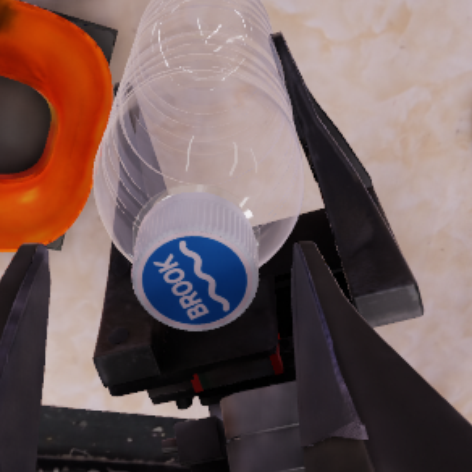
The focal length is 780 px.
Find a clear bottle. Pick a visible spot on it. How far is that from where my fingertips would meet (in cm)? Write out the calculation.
Where the fingertips would meet: pixel (165, 295), depth ≈ 19.5 cm
Clear bottle: pixel (194, 37), depth ≈ 25.6 cm
Ahead = object depth - fingertip depth = 25.6 - 19.5 = 6.1 cm
Right of the fingertips ≈ 1.0 cm
Down from the fingertips ≈ -7.7 cm
Total distance = √(ahead² + right² + down²) = √(6.1² + 1.0² + (-7.7)²) = 9.9 cm
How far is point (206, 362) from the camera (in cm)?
26.3
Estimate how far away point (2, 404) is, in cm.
14.5
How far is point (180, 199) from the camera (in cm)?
19.0
